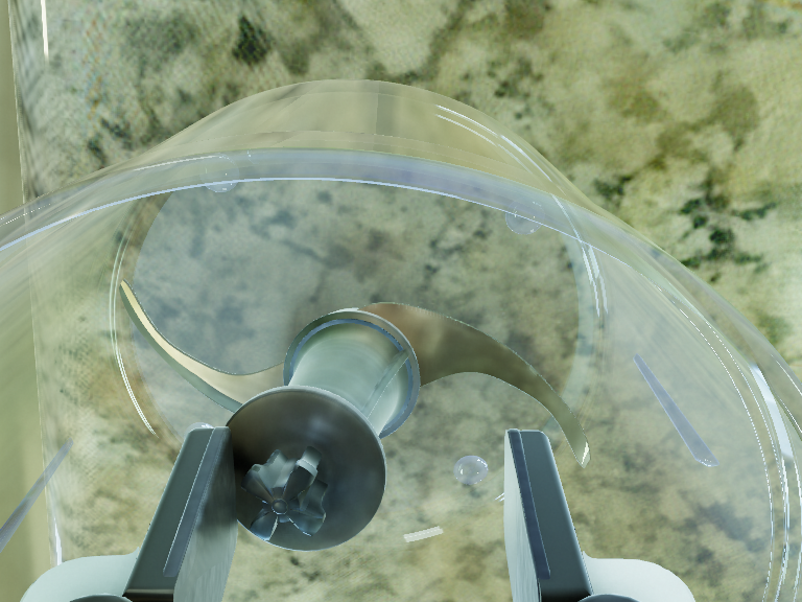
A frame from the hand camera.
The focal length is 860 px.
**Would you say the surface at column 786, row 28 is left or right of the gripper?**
Aligning the TCP with the surface at column 786, row 28 requires a shift to the right.

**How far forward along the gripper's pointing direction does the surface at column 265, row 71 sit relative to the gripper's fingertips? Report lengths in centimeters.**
Along where the gripper points, the separation between its tips and the surface at column 265, row 71 is 7.1 centimeters.

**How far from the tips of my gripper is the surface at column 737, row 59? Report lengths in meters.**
The surface at column 737, row 59 is located 0.118 meters from the end effector's fingertips.

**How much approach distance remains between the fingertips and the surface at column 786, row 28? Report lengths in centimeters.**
The axial distance from the jaws to the surface at column 786, row 28 is 7.2 centimeters.

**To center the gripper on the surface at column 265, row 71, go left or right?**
The lateral correction needed for the surface at column 265, row 71 is to the left.

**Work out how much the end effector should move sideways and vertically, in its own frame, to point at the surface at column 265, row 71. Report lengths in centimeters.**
In the gripper's frame, pointing the fingers straight at the surface at column 265, row 71 calls for a shift of 2.3 centimeters left and 5.3 centimeters up.

